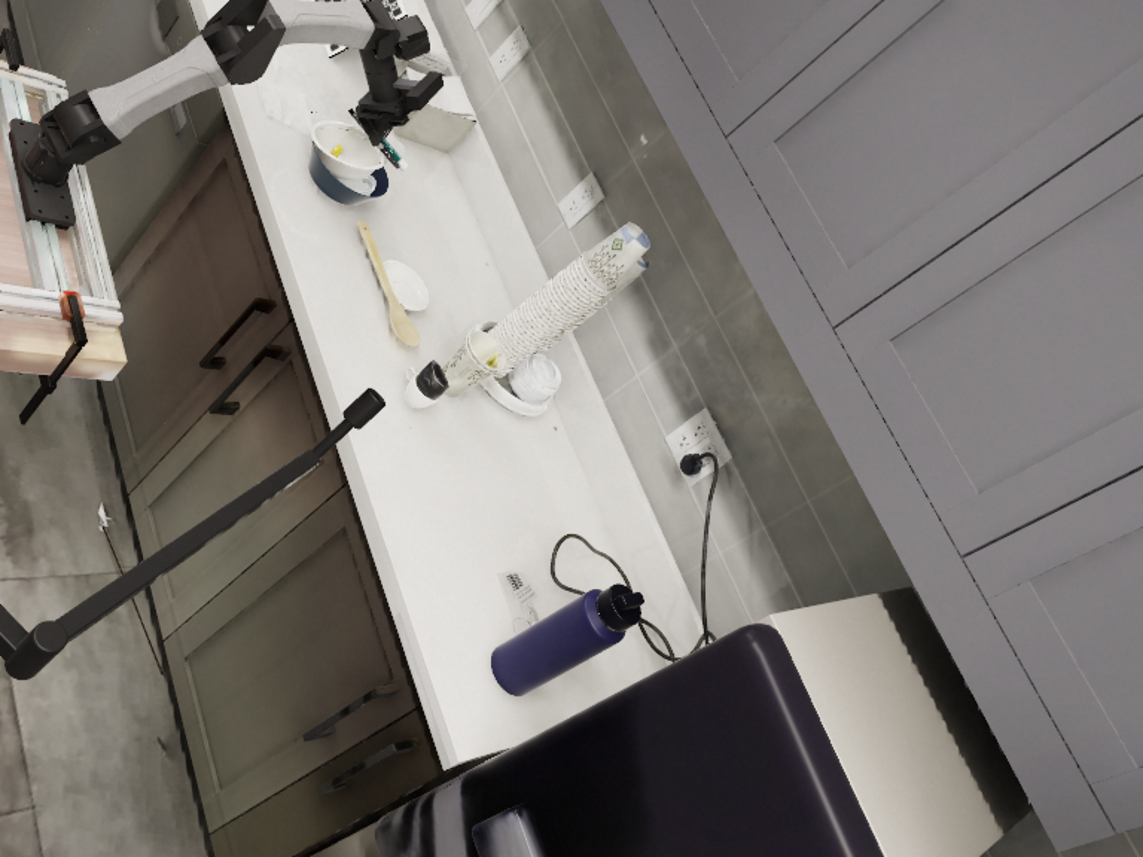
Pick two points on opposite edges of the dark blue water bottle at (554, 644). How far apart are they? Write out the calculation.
Physical size ~ 9.0 cm
Edge pixels: (540, 620), (569, 670)
Size in the image = sqrt((569 - 540)**2 + (670 - 620)**2) = 58 px
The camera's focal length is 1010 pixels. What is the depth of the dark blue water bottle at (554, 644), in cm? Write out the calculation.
Distance from the camera = focal length * physical size / size in the image = 1010 * 9.0 / 58 = 156.7 cm
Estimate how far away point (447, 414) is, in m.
1.899
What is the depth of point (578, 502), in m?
2.046
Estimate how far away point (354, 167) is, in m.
1.927
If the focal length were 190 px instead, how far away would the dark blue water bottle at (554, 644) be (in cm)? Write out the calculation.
Distance from the camera = focal length * physical size / size in the image = 190 * 9.0 / 58 = 29.5 cm
